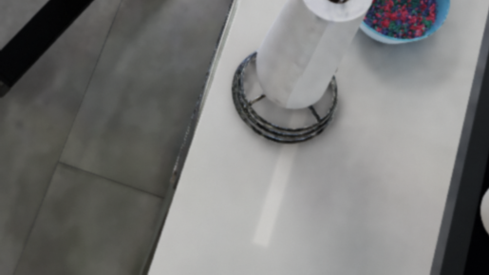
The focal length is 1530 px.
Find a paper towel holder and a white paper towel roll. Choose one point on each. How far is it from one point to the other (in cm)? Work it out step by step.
Paper towel holder: pixel (320, 127), depth ≈ 236.7 cm
White paper towel roll: pixel (287, 47), depth ≈ 221.7 cm
Gap in the image plane ≈ 14.2 cm
Depth gap = 236.7 - 221.7 = 15.0 cm
Total distance = √(gap in the image plane² + depth gap²) = √(14.2² + 15.0²) = 20.7 cm
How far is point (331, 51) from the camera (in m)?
2.19
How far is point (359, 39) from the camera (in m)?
2.48
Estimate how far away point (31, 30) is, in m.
3.12
